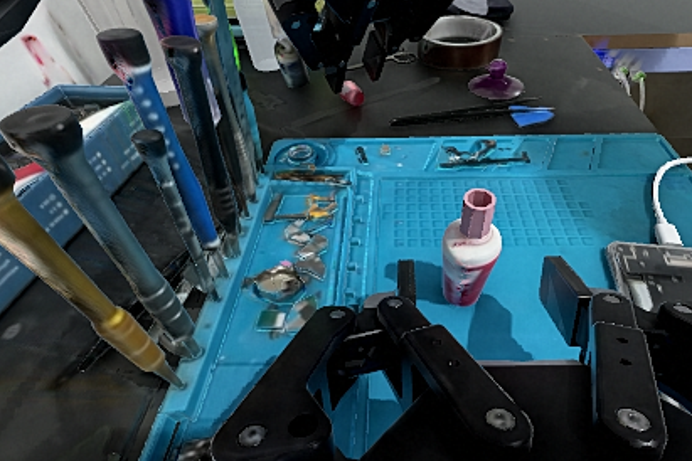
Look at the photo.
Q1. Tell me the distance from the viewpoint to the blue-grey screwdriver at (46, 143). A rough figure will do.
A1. About 9cm

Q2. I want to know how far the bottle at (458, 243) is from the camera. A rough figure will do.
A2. About 16cm

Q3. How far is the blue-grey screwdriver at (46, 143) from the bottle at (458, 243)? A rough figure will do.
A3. About 13cm

